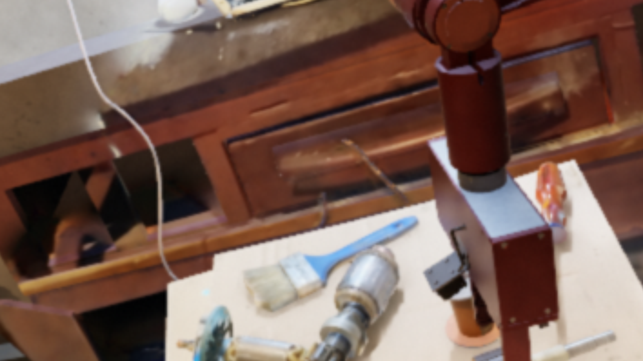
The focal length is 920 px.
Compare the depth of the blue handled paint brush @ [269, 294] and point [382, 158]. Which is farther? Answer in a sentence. Looking at the blue handled paint brush @ [269, 294] and point [382, 158], the one further back is point [382, 158].
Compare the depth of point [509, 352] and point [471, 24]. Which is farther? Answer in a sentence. Looking at point [509, 352] and point [471, 24], the one further back is point [509, 352].
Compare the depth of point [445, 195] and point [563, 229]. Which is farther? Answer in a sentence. Looking at point [445, 195] and point [563, 229], the one further back is point [563, 229].
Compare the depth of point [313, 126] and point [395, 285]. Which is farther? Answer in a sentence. Looking at point [313, 126] and point [395, 285], the one further back is point [313, 126].
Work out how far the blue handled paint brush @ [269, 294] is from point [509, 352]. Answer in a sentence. In the real scene, the blue handled paint brush @ [269, 294] and point [509, 352] are separated by 0.334 meters, point to point.
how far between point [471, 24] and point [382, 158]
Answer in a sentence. The actual distance between point [471, 24] and point [382, 158] is close to 0.599 meters.
